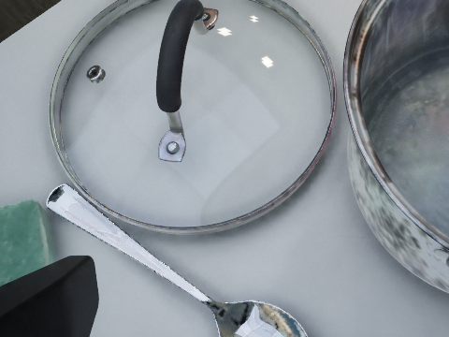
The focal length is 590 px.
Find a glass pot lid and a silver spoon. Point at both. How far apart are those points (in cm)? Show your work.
Glass pot lid: at (173, 125), depth ≈ 31.1 cm
Silver spoon: at (80, 208), depth ≈ 32.8 cm
Difference in the image plane ≈ 7.1 cm
Depth difference = 32.8 - 31.1 = 1.7 cm
Distance = √(difference in the image plane² + depth difference²) = √(7.1² + 1.7²) = 7.3 cm
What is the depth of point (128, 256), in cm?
32.0
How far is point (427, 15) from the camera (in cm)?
32.1
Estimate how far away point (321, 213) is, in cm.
33.0
